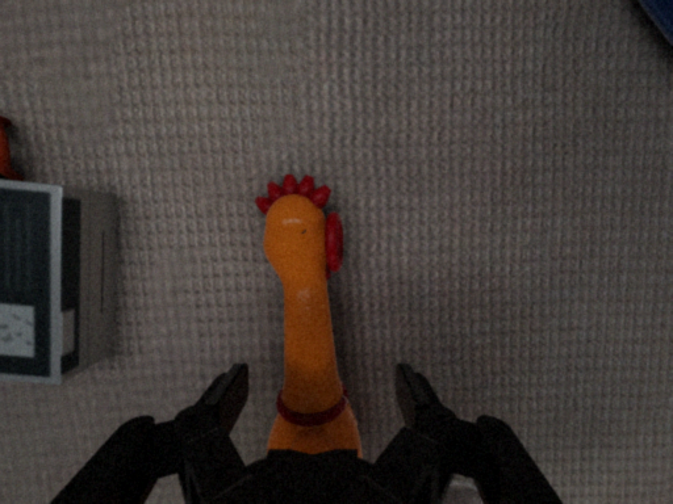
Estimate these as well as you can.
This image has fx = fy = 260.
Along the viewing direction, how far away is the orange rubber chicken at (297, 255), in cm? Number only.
15.8
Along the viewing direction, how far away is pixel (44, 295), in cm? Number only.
15.8
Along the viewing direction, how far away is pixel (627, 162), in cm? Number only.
19.9
